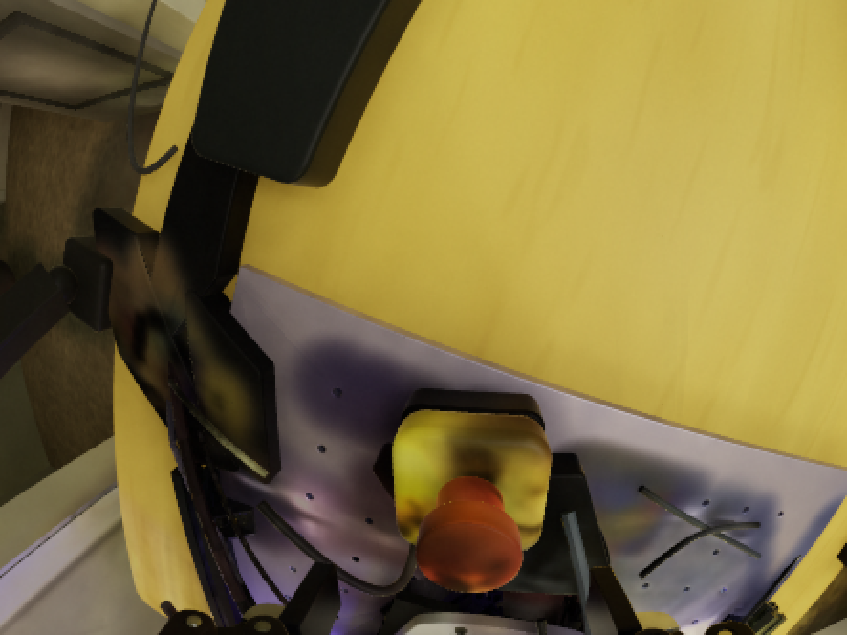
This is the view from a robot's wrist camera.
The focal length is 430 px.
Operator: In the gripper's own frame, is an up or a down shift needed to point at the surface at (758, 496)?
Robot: down
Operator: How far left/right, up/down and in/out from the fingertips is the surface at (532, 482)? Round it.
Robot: right 3 cm; up 2 cm; forward 4 cm
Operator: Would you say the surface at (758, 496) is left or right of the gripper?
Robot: right
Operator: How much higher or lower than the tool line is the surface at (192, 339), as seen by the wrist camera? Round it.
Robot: up 8 cm
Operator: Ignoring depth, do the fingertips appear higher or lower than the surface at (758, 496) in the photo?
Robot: lower
